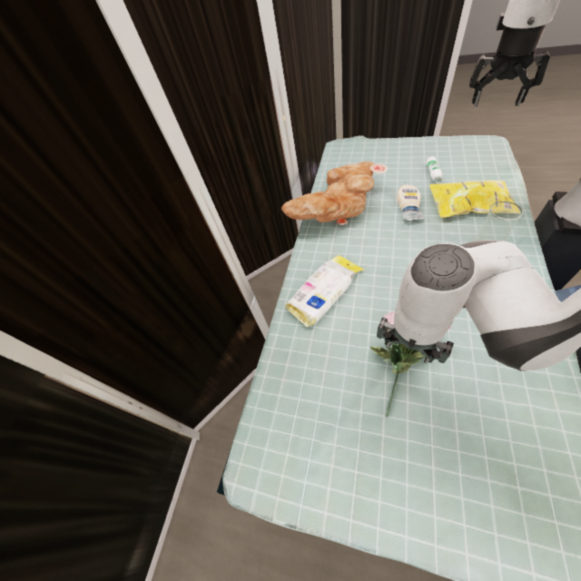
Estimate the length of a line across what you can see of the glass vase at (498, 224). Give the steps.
Actual size ~ 5.8 cm
Edge pixels: (486, 218), (510, 231)
Apparent size = sqrt((510 - 486)**2 + (231 - 218)**2) = 27 px
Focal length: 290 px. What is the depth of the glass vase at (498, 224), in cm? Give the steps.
Depth = focal length * actual size / apparent size = 290 * 5.8 / 27 = 62.3 cm
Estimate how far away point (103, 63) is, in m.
0.508
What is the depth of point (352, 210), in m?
0.975
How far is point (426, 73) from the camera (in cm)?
168.5
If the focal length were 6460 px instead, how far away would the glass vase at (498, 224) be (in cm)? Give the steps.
Depth = focal length * actual size / apparent size = 6460 * 5.8 / 27 = 1387.7 cm
